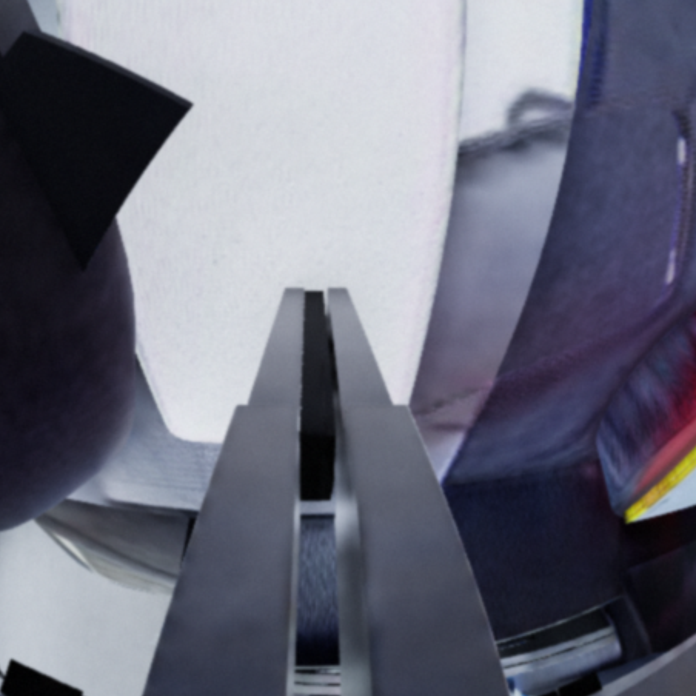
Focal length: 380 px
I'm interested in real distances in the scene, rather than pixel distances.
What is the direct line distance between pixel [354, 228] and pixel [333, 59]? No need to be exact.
3 cm
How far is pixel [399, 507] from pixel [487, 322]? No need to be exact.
9 cm
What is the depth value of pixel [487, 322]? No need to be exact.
11 cm
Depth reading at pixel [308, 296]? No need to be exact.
8 cm
